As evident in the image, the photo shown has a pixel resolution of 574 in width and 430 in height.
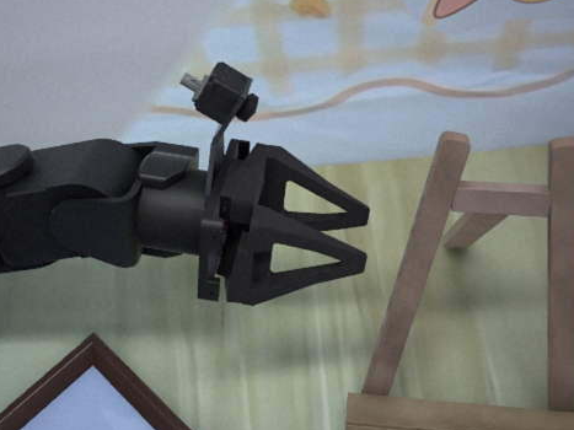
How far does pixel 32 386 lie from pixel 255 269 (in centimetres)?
25.9

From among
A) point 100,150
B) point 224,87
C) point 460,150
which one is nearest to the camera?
point 224,87

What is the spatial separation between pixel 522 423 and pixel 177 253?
0.912 ft

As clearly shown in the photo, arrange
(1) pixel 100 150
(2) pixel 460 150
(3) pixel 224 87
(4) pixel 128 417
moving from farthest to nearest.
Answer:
(4) pixel 128 417
(1) pixel 100 150
(2) pixel 460 150
(3) pixel 224 87

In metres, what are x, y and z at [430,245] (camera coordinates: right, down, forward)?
(0.095, 0.020, 0.499)

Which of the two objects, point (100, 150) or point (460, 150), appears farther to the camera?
point (100, 150)

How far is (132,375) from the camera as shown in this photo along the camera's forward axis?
611mm

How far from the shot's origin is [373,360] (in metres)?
0.560

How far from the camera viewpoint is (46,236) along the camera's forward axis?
0.489m

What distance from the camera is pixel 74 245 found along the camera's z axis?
47.9 cm

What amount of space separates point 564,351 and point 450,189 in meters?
0.155

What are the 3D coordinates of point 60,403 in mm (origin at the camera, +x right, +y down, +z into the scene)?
(-186, 155, 612)

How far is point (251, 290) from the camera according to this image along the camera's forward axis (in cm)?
46.9

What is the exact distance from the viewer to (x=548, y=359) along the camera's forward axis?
53.8 centimetres

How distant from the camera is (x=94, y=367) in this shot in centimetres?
62.8

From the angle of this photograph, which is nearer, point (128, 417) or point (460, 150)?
point (460, 150)

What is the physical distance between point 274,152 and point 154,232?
0.097m

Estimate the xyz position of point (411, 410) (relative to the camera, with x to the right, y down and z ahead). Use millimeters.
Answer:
(92, 145, 558)

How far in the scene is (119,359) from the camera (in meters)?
0.621

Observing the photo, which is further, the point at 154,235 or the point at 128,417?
the point at 128,417

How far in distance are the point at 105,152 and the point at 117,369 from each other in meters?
0.210

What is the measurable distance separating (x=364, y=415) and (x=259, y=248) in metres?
0.179

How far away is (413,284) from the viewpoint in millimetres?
516
